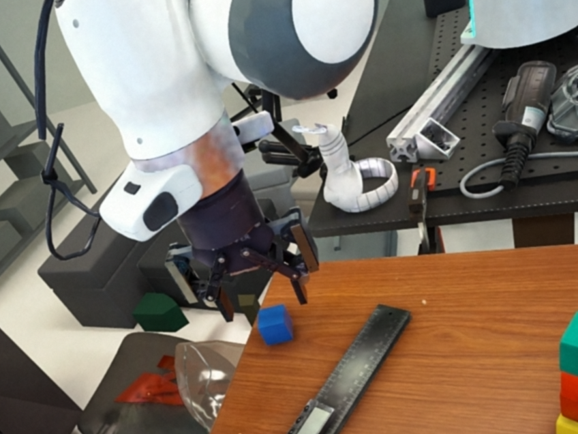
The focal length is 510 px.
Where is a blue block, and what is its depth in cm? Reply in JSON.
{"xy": [277, 319], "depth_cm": 54.5}
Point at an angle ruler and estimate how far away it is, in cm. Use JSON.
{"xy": [356, 371], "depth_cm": 47.8}
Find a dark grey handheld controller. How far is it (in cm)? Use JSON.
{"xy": [525, 123], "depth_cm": 61.8}
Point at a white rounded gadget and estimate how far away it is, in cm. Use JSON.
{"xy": [345, 194], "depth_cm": 68.5}
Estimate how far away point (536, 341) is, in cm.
43.9
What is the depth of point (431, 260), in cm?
55.8
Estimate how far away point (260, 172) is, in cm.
194.1
